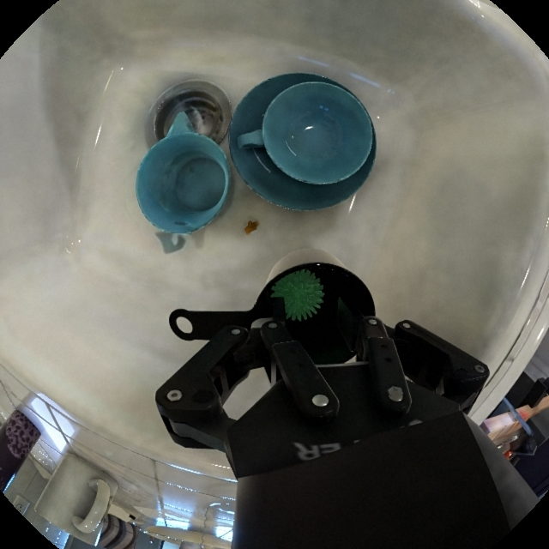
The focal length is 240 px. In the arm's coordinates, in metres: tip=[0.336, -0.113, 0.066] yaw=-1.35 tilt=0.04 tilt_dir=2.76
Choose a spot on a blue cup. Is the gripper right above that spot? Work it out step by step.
Blue cup: at (195, 163)
Going straight down, the gripper lands at: (309, 306)
Gap right in the image ≈ -0.117 m
Gap up in the image ≈ 0.118 m
Image right, in the arm's axes = (cos(yaw), sin(yaw)) = (cos(-1.35), sin(-1.35)) = (0.219, -0.976)
Image up, in the arm's axes = (-sin(yaw), cos(yaw)) = (0.976, 0.219)
Move = gap right * image right + gap up * image up = -0.117 * (0.219, -0.976) + 0.118 * (0.976, 0.219) = (0.090, 0.140) m
New position = tip + move = (0.336, -0.113) + (0.090, 0.140) = (0.426, 0.027) m
Length of the move = sqrt(0.090^2 + 0.140^2) = 0.166 m
Lined up (within 0.02 m)? 0.166 >= 0.02, so no
